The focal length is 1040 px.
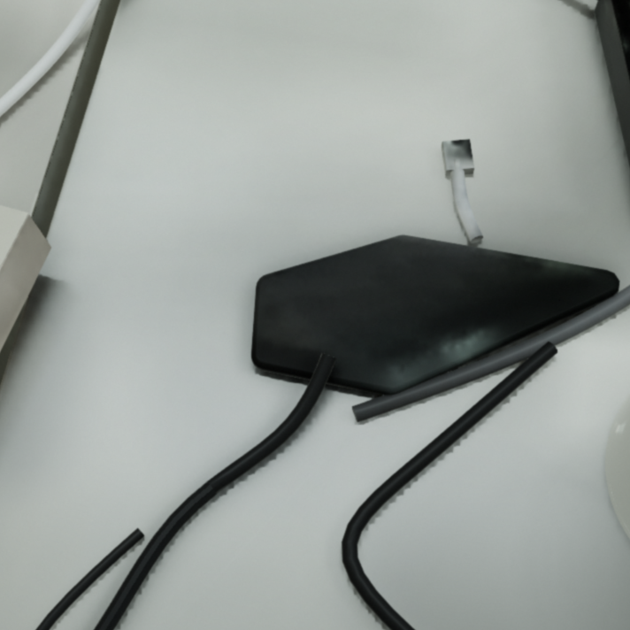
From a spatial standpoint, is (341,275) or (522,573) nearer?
(522,573)

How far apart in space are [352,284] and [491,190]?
7.6cm

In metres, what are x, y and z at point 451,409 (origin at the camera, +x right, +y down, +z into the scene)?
(0.053, 0.037, 0.405)

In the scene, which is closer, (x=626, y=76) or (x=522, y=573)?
(x=522, y=573)

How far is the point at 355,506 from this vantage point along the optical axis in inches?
15.41

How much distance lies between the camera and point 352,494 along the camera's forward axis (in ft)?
1.29

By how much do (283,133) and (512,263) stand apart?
115 millimetres

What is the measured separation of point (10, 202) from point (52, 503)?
0.428 feet

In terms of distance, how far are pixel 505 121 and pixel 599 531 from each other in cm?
18.0

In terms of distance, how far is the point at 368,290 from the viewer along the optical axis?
0.42 m

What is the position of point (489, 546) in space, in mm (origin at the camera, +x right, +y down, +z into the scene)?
(65, 86, 385)

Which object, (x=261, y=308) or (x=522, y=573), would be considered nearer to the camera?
(x=522, y=573)

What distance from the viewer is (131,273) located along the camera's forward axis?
429mm

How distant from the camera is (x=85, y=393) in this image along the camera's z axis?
0.41m

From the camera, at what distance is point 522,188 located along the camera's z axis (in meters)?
0.44

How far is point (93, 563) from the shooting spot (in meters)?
0.39

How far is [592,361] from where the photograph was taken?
16.17 inches

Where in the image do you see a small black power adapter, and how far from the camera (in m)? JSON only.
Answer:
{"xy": [433, 319], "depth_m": 0.411}
